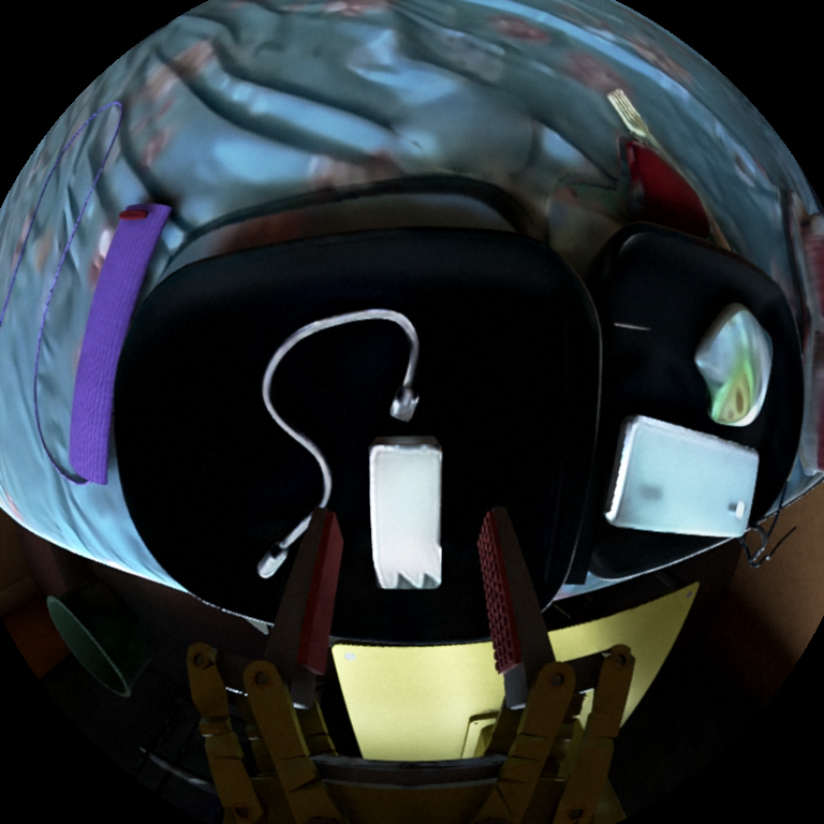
lateral delta fingertips to the small translucent packet at pixel (744, 341)
A) left 207 mm
B) right 207 mm
=> B
What about the white power bank at pixel (709, 479), within 90 mm of the jaw tips?
A) No
B) Yes
=> A
How far to go forward till I'm level with the small translucent packet at pixel (744, 341)?
A) 27 mm
B) 48 mm
=> B
